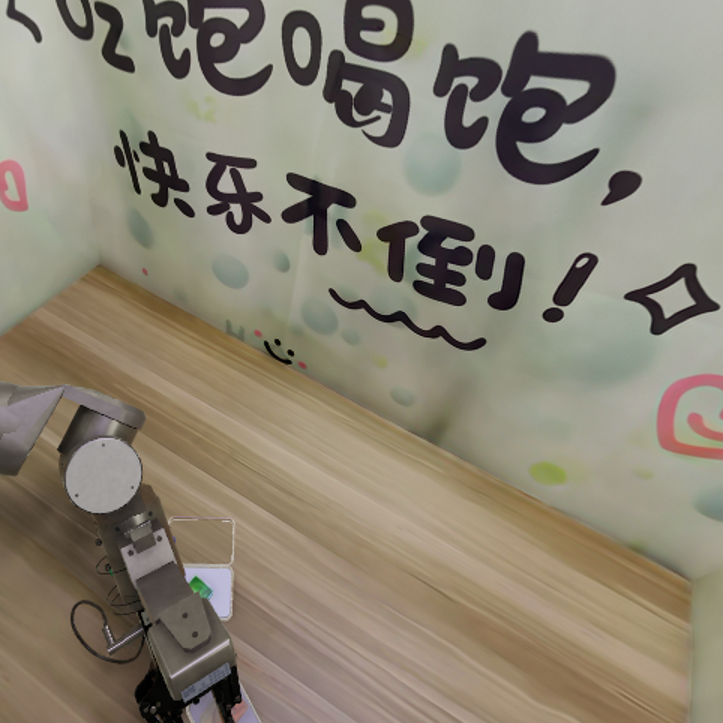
Operator: Find the distance between the spot at 344,557 and the camera.
(A) 693 mm
(B) 2049 mm
(C) 1191 mm
Robot: (A)
Operator: Find the distance between the spot at 17,315 and the camera.
(A) 524 mm
(B) 774 mm
Robot: (B)
Operator: Find the distance between the spot at 714,575 and the camera.
(A) 516 mm
(B) 1094 mm
(C) 354 mm
(D) 752 mm
Robot: (D)
Operator: Find the distance between the spot at 177,339 and the camera.
(A) 514 mm
(B) 838 mm
(C) 315 mm
(D) 1366 mm
Robot: (B)
Operator: Find the distance between the spot at 713,326 and the camera.
(A) 276 mm
(B) 136 mm
(C) 1139 mm
(D) 561 mm
Robot: (D)
Operator: Find the distance between the spot at 429,263 and the camera.
(A) 1996 mm
(B) 592 mm
(C) 323 mm
(D) 1087 mm
Robot: (B)
Operator: How far away from the viewer does the spot at 0,566 sit?
(A) 576 mm
(B) 267 mm
Robot: (A)
Operator: Find the real distance, not the image one, between the spot at 0,566 and the spot at 17,315.
(A) 1359 mm
(B) 2557 mm
(C) 722 mm
(D) 384 mm
Robot: (D)
